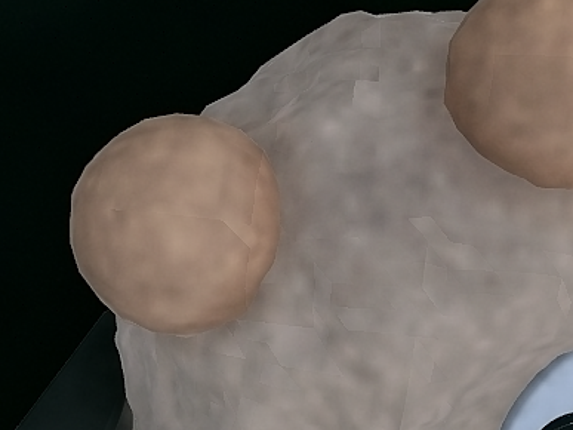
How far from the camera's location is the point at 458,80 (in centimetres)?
9.8

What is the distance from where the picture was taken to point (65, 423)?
0.112m

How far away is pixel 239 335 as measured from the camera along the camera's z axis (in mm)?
101

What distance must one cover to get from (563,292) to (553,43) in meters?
0.019

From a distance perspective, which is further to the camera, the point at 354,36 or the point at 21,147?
the point at 21,147

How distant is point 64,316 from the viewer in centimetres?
14.5

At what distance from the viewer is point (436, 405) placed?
9.7 cm

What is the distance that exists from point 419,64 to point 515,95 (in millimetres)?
13

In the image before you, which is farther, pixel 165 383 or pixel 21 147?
pixel 21 147

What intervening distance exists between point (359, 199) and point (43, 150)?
5.5cm

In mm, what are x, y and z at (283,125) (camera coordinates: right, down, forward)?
(0, -7, 104)

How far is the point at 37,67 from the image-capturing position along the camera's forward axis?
141mm

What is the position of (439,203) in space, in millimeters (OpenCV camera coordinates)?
(12, -1, 97)

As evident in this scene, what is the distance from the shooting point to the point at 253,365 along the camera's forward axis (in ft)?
0.329

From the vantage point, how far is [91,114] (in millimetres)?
143
